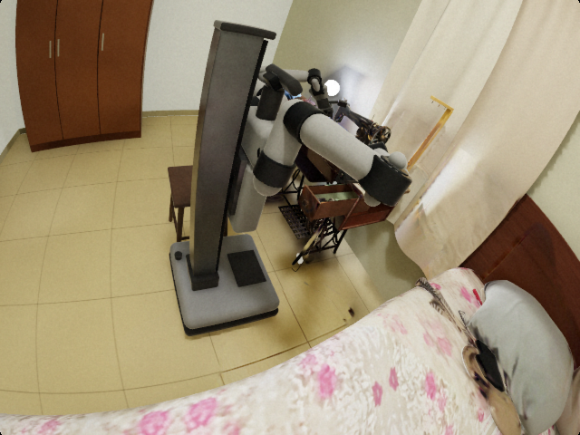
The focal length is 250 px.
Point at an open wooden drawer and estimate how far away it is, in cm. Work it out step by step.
Pixel: (328, 210)
Edge pixels: (297, 203), (356, 201)
Size in the image = √((356 - 297)² + (203 - 201)²) = 59 px
Physical size ≈ 25.2 cm
Distance = focal length · physical size / size in the image = 250 · 25.2 / 59 = 106.8 cm
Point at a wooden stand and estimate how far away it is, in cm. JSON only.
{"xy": [437, 130], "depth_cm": 96.8}
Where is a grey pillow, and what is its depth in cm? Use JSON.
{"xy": [513, 319], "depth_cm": 59.8}
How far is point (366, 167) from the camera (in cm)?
42.0
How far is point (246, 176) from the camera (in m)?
0.703
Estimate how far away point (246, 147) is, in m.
0.699
